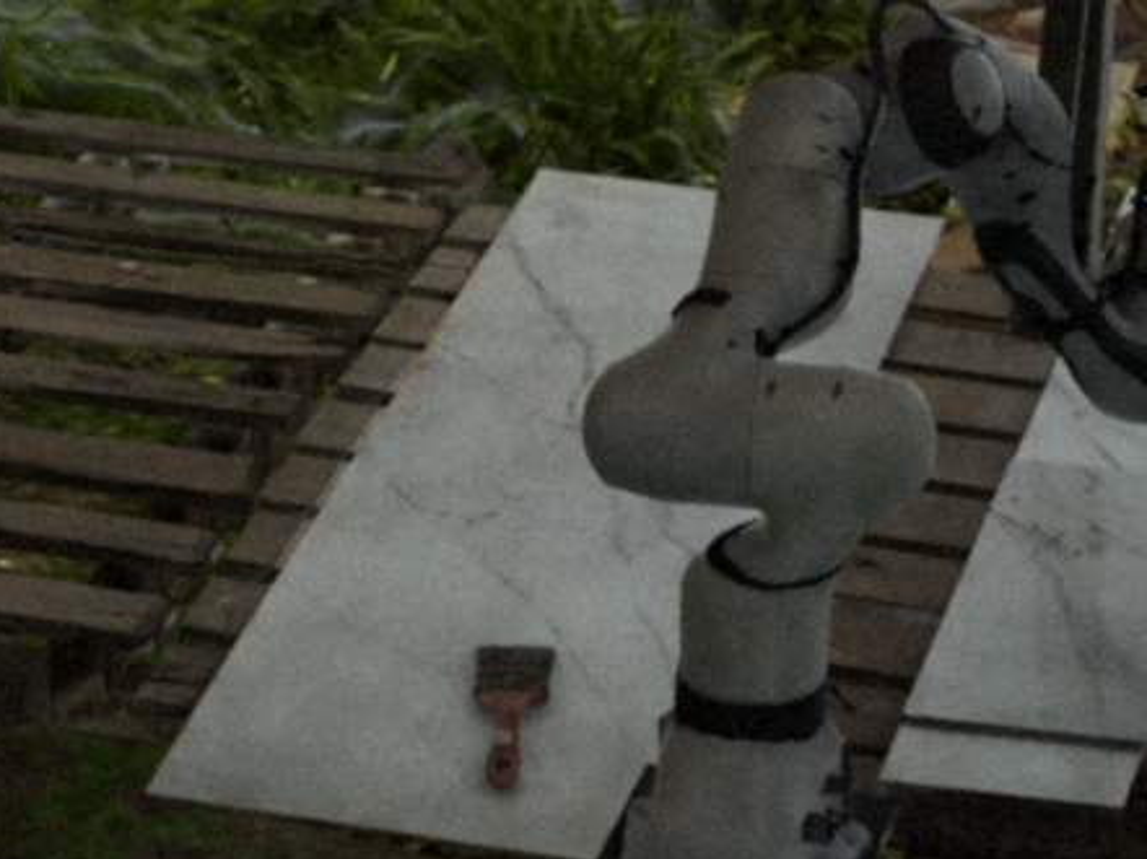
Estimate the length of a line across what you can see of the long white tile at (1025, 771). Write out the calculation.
Physical span ≈ 20.2 cm
Opposite edges: (887, 756), (1133, 784)
Span in pixels = √((1133 − 887)² + (784 − 756)²) = 248 px
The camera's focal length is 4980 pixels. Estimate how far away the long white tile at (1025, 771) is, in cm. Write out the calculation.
Depth = focal length × physical span ÷ span in pixels = 4980 × 20.2 ÷ 248 = 405.6 cm
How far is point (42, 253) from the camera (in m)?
4.974
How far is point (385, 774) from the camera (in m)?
4.138
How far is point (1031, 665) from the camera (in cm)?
420.3
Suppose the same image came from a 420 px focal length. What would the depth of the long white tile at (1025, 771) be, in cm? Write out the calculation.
Depth = focal length × physical span ÷ span in pixels = 420 × 20.2 ÷ 248 = 34.2 cm
